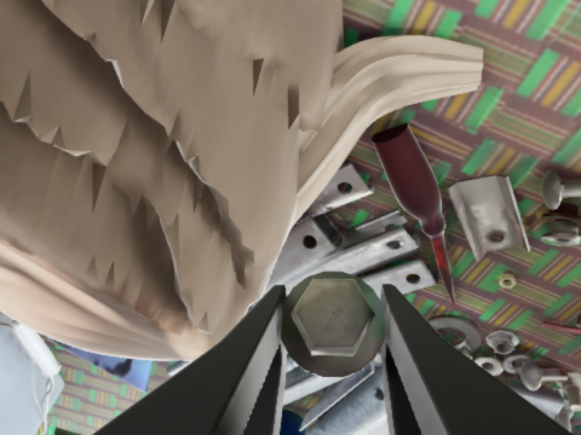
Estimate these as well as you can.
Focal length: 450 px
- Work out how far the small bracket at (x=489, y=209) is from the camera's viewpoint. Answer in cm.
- Approx. 30.6 cm
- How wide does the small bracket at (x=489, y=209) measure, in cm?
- Approx. 3.7 cm
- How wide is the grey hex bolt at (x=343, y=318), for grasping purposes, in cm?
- Approx. 2.4 cm
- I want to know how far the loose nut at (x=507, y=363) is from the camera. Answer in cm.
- Approx. 39.0 cm
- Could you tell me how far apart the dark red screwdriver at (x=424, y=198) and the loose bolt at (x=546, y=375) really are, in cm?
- Approx. 21.6 cm
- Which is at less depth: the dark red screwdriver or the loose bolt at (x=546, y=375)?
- The dark red screwdriver
